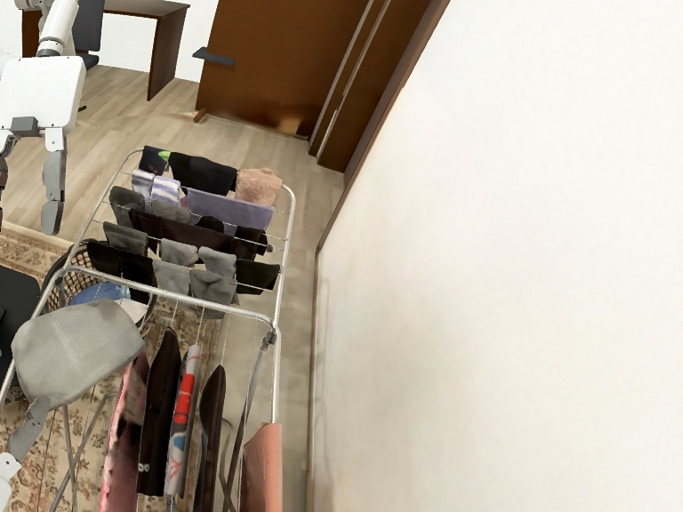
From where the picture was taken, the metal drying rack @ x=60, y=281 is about 57.4 cm away.
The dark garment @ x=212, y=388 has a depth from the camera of 62.7 cm.
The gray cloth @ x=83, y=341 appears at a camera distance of 50.5 cm.
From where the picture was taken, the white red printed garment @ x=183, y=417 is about 55.3 cm away.
